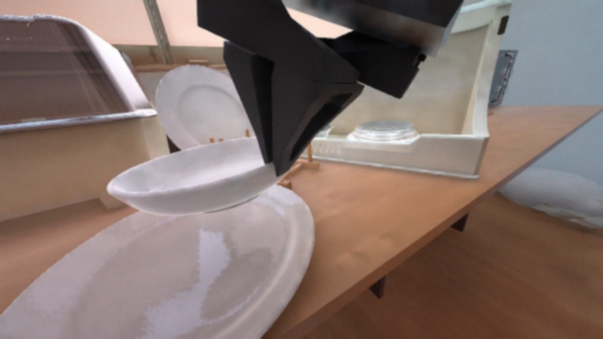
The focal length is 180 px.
The spot at pixel x=224, y=79 is how far from the camera?
A. 0.476 m B. 1.479 m C. 0.270 m D. 0.839 m
A. 0.476 m
From where this photo was taken, how far away is the white dish at x=183, y=180?
A. 0.297 m B. 0.182 m C. 0.111 m D. 0.484 m
B. 0.182 m
Please compute the straight-line distance between the white dish at x=183, y=180 and the pale saucer at x=393, y=125.
A. 0.829 m B. 0.337 m C. 0.529 m D. 0.215 m
C. 0.529 m
How far back from the lens is the pale saucer at x=393, y=125?
A. 0.514 m B. 0.185 m C. 0.366 m D. 0.260 m
A. 0.514 m
